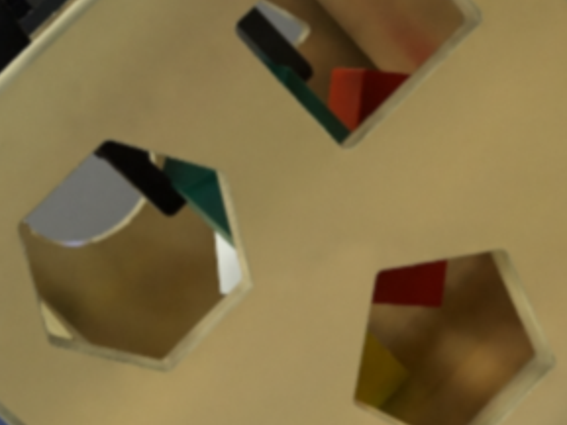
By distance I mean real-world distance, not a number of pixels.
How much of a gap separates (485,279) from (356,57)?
0.083 meters

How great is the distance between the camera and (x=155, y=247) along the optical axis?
37.1cm

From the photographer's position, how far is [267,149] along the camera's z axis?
242mm

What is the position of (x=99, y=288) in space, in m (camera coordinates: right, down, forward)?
(-0.054, 0.022, 0.369)

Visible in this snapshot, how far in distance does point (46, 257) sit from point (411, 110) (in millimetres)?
153

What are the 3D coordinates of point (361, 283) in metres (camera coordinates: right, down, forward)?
(0.016, 0.014, 0.249)

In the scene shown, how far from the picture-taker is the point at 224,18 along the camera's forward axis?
237 millimetres

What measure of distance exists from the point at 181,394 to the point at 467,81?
8.4cm

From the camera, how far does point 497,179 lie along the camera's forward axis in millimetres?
254

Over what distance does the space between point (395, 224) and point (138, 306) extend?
14.1cm

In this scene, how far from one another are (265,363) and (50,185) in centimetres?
5.5

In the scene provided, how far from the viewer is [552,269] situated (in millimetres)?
259

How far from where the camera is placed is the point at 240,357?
0.245 metres

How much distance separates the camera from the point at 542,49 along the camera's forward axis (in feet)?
0.830

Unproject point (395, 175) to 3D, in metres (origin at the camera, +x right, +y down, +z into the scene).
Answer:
(0.022, -0.007, 0.249)

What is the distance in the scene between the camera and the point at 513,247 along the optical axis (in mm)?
256

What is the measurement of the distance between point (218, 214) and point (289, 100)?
0.045m

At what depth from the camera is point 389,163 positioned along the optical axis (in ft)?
0.814
